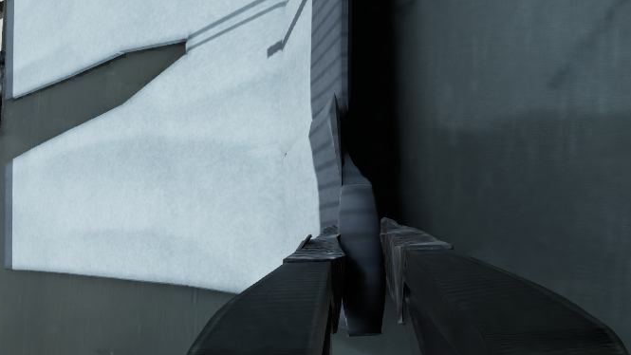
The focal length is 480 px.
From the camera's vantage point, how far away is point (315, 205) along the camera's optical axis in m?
0.19

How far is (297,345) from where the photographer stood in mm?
74

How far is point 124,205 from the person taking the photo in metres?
0.34

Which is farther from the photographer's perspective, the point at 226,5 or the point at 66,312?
the point at 66,312

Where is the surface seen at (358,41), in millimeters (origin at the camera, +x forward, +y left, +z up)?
(222, -19, 62)

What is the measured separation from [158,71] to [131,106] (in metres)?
0.03

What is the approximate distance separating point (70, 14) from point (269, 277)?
0.40 m

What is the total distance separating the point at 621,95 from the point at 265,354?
0.14 meters

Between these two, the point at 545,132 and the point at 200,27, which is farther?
the point at 200,27

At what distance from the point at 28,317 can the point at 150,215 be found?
0.785ft

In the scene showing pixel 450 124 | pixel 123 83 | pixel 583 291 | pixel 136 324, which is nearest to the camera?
pixel 583 291

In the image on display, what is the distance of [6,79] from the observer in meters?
0.51

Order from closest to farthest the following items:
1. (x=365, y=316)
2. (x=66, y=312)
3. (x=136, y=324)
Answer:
(x=365, y=316) → (x=136, y=324) → (x=66, y=312)

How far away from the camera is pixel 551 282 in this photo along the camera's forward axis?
164 millimetres

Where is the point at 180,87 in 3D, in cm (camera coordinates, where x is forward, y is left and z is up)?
(30.3, 8.4, 5.6)

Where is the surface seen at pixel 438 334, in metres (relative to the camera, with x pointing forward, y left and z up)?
(0.114, -0.029, -0.037)

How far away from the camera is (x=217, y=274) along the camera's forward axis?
26.6cm

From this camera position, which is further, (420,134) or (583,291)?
(420,134)

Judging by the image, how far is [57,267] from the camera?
0.41 m

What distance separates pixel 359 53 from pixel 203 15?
118 millimetres

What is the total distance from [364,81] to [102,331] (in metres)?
0.28

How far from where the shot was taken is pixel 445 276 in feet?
0.32

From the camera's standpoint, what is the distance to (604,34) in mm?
158
